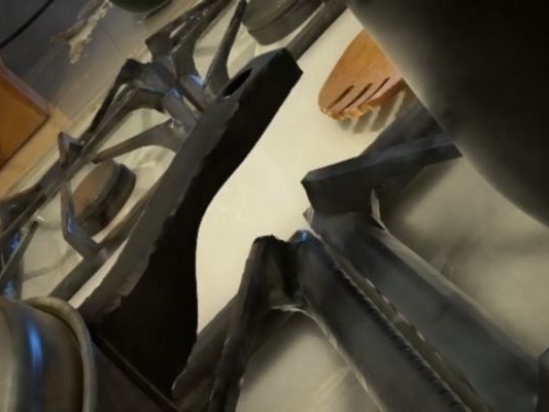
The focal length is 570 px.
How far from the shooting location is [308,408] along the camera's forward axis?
0.219 meters

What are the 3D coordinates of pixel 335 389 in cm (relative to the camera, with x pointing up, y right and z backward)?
(-7.0, 2.3, -21.6)

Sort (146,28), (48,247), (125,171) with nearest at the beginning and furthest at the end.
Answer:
1. (125,171)
2. (48,247)
3. (146,28)

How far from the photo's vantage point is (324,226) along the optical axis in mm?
217

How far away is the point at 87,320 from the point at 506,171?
0.105 meters

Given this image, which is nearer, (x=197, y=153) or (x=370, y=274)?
(x=197, y=153)

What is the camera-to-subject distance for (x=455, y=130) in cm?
10.3

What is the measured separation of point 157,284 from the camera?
15.2cm

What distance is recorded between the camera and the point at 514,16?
6.0 cm

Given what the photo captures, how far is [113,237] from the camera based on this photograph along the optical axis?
14.23 inches

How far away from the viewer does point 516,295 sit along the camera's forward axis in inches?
7.45

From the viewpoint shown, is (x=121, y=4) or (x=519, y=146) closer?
(x=519, y=146)

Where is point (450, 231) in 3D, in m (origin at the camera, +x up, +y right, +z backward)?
(-0.010, 0.068, -0.219)

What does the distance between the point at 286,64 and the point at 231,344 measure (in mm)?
91

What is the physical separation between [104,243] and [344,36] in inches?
7.72

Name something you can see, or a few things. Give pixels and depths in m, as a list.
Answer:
- lidded pot (136,365): 0.147 m
- burner grate (199,94): 0.411 m

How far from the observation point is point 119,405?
11.7 cm

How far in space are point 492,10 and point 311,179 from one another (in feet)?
0.480
